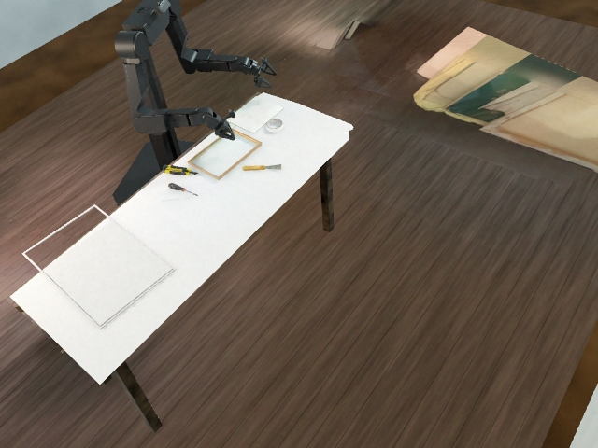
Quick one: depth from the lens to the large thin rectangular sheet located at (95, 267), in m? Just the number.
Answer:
2.43
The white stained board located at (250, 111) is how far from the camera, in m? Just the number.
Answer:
3.10
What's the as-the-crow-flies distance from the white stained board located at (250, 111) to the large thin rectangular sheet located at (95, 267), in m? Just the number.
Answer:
1.19
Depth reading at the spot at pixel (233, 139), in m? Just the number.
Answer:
2.84
